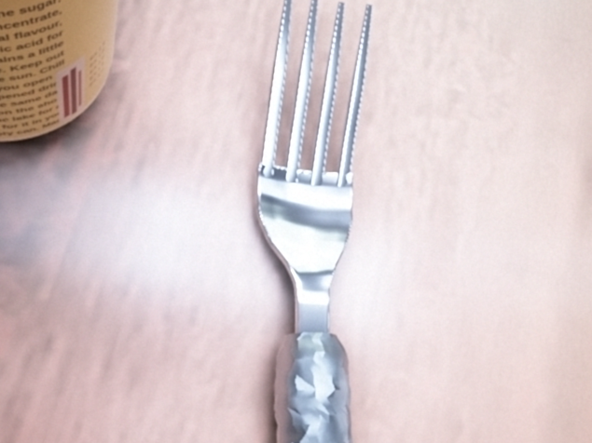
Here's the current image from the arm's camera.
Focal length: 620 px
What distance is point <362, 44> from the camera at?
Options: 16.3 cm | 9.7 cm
16.3 cm
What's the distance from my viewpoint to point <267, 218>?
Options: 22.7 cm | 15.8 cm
15.8 cm
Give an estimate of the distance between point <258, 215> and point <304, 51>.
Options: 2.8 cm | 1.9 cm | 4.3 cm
4.3 cm
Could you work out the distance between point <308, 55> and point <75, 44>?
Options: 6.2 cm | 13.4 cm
6.2 cm
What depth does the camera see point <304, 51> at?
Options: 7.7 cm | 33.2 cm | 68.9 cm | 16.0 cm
16.0 cm
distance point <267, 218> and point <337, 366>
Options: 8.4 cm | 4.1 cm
4.1 cm
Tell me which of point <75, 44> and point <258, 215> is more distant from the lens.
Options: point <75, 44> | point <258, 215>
point <258, 215>
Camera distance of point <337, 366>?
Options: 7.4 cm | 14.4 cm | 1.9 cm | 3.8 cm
14.4 cm
